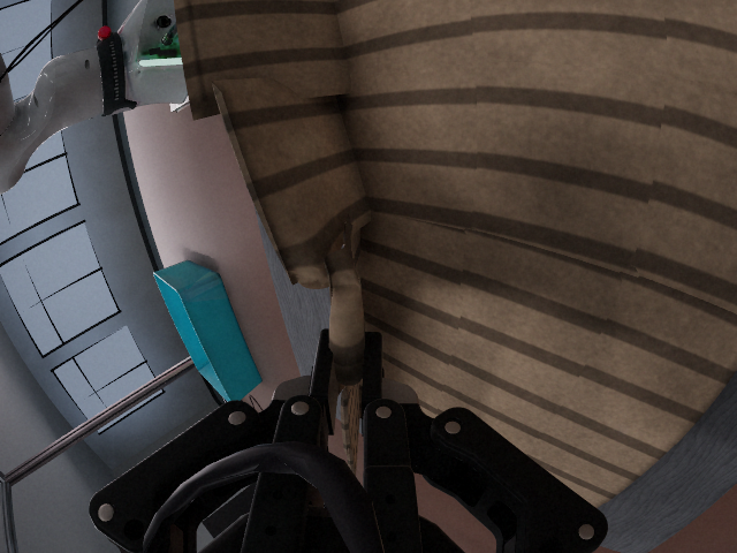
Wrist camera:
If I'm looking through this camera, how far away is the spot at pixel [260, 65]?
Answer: 11.2 centimetres
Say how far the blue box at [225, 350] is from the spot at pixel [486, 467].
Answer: 70.3 centimetres
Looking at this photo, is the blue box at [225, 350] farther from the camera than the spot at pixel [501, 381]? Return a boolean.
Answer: true
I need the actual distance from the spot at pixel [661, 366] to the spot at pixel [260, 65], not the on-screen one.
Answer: 20.8 centimetres
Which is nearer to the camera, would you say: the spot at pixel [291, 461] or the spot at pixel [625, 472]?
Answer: the spot at pixel [291, 461]
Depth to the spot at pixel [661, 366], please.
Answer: 9.6 centimetres
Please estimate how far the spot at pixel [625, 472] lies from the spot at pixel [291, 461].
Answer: 19.3 centimetres
